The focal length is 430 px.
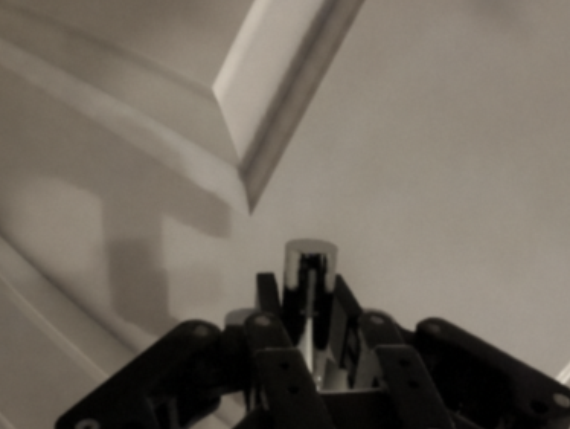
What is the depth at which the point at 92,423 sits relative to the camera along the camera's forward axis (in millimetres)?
77

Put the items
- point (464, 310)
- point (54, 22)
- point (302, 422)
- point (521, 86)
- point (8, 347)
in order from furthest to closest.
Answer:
point (54, 22)
point (8, 347)
point (464, 310)
point (521, 86)
point (302, 422)

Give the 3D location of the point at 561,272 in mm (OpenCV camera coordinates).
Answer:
(129, 22, 173)

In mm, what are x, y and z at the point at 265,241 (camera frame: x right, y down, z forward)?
(-10, 14, 218)

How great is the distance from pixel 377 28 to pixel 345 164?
0.065 meters

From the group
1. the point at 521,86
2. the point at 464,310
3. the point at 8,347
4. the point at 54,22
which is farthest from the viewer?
the point at 54,22

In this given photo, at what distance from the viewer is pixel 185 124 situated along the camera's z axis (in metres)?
0.234

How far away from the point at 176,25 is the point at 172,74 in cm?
2.8

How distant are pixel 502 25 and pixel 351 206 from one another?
0.111 metres

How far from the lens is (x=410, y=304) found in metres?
0.199

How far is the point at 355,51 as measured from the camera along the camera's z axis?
0.188 meters

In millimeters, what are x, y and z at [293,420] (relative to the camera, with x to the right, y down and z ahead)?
(2, 40, 79)

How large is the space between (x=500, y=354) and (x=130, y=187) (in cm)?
20.7

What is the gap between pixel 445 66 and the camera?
6.95 inches

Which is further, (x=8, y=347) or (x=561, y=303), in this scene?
(x=8, y=347)

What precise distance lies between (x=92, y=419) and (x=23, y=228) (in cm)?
25.3

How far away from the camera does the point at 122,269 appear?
25.2cm

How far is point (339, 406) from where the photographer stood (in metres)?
0.094

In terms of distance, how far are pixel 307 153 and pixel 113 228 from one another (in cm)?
12.8

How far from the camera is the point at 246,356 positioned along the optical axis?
121 mm

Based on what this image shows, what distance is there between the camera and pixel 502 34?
0.166 meters

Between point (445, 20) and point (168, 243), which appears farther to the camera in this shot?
point (168, 243)
